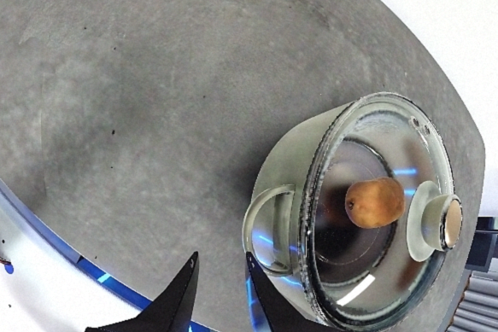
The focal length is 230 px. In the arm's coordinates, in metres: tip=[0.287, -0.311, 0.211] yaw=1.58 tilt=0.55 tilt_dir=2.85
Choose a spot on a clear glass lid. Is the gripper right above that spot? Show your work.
Clear glass lid: pixel (385, 147)
Where the gripper would land: (202, 225)
Offset right in the picture ≈ 0.124 m
Offset up in the picture ≈ 0.072 m
Picture right, in the arm's axes = (cos(yaw), sin(yaw)) = (cos(1.58), sin(1.58)) = (-0.009, 1.000)
Picture up, in the arm's axes = (-sin(yaw), cos(yaw)) = (-1.000, -0.009)
Move = offset right × picture right + offset up × picture up = 0.124 × (-0.009, 1.000) + 0.072 × (-1.000, -0.009) = (-0.073, 0.123) m
New position = tip + move = (0.287, -0.311) + (-0.073, 0.123) = (0.214, -0.188) m
Distance to move = √((-0.073)² + 0.123²) = 0.143 m
Lined up (within 0.02 m)? 0.143 ≥ 0.02, so no
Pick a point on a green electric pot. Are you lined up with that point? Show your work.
Green electric pot: pixel (284, 210)
Where the gripper would land: (202, 225)
Offset right in the picture ≈ 0.052 m
Offset up in the picture ≈ 0.027 m
Picture right, in the arm's axes = (cos(yaw), sin(yaw)) = (cos(1.58), sin(1.58)) = (-0.009, 1.000)
Picture up, in the arm's axes = (-sin(yaw), cos(yaw)) = (-1.000, -0.009)
Move = offset right × picture right + offset up × picture up = 0.052 × (-0.009, 1.000) + 0.027 × (-1.000, -0.009) = (-0.027, 0.052) m
New position = tip + move = (0.287, -0.311) + (-0.027, 0.052) = (0.260, -0.259) m
Distance to move = √((-0.027)² + 0.052²) = 0.059 m
Lined up (within 0.02 m)? 0.059 ≥ 0.02, so no
